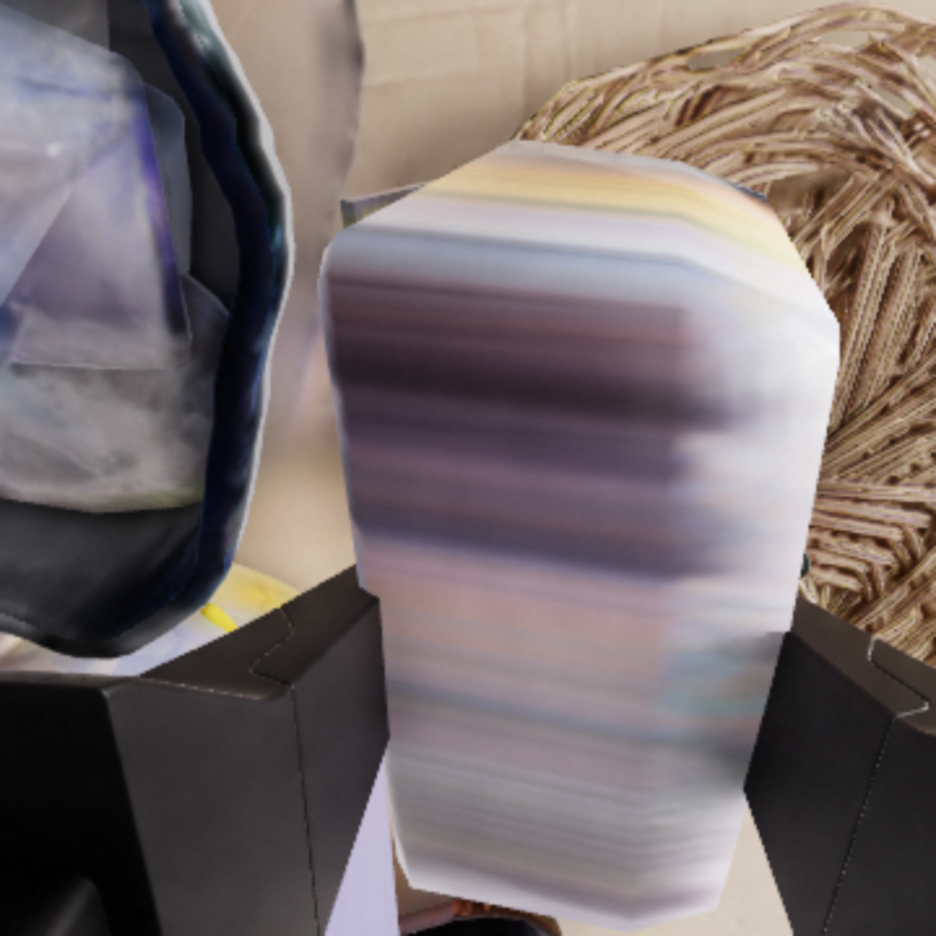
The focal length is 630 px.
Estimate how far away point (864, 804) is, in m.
0.06
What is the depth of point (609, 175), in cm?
10.4
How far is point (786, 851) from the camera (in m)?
0.08
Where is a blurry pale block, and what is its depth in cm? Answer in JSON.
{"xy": [627, 386], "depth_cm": 6.4}
